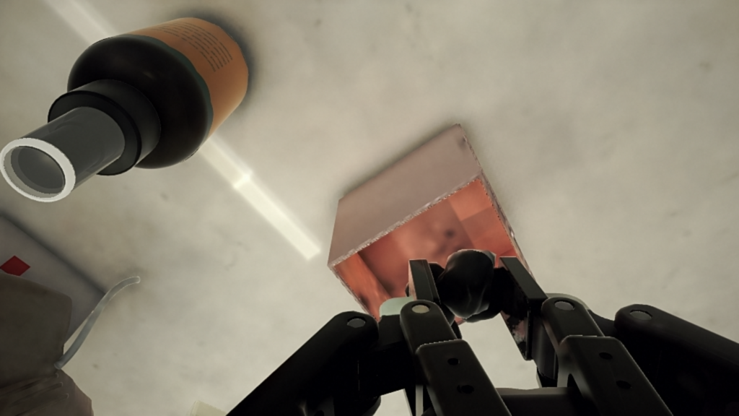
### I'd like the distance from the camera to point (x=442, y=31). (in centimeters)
around 20.8 centimeters

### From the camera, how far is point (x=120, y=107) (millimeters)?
around 124 millimeters

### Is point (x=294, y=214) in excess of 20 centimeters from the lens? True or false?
true

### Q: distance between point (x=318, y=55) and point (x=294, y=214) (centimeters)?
around 9.4 centimeters

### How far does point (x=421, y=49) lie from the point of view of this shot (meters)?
around 0.212 meters

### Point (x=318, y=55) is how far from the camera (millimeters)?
around 213 millimeters

